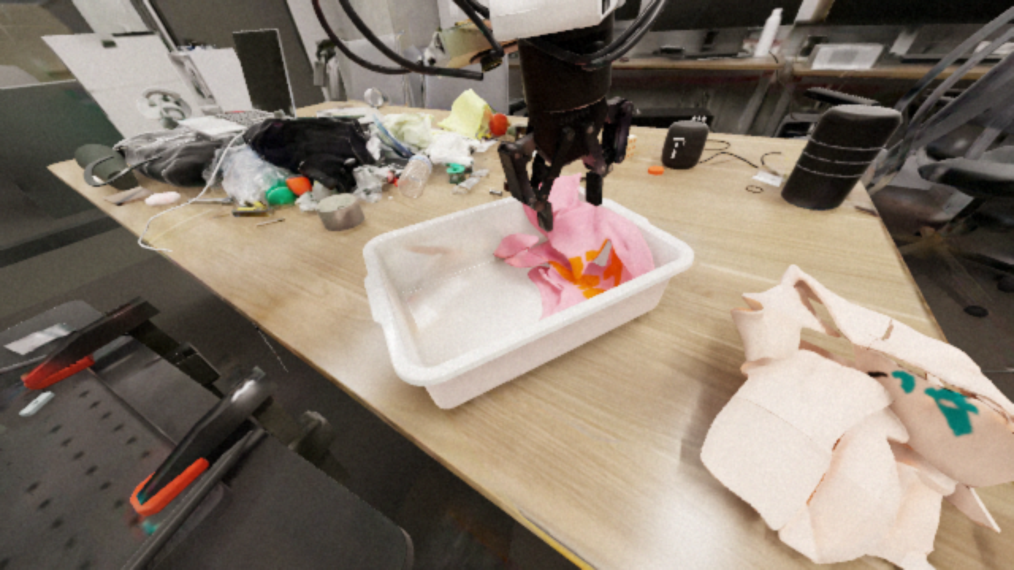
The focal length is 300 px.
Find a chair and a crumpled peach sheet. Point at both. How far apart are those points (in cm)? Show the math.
Chair: at (978, 103), depth ≈ 100.0 cm
Crumpled peach sheet: at (862, 420), depth ≈ 23.5 cm
Difference across the image ≈ 145.8 cm
Depth difference = 100.0 - 23.5 = 76.5 cm
Distance = √(difference across the image² + depth difference²) = √(145.8² + 76.5²) = 164.7 cm
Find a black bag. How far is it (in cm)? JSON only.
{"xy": [157, 162], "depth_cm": 87.2}
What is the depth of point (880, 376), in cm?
24.7
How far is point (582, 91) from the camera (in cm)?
23.4
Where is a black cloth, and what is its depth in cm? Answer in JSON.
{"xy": [297, 151], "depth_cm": 72.6}
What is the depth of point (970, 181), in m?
1.114
